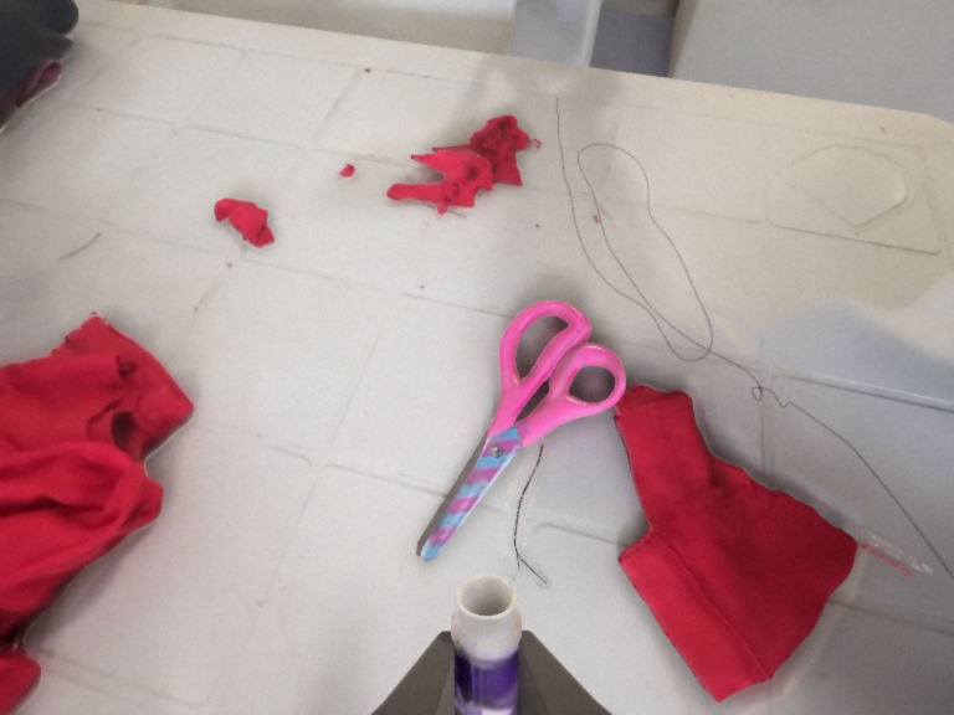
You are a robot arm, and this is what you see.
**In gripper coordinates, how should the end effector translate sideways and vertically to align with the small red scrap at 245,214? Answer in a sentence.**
To line the gripper up with the small red scrap at 245,214 in its own frame, it should move 5.2 in left and 4.8 in up.

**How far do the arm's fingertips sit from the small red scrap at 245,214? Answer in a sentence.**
From the end effector fingertips to the small red scrap at 245,214 it is 10.3 in.

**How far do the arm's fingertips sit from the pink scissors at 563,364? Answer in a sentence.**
From the end effector fingertips to the pink scissors at 563,364 it is 5.6 in.

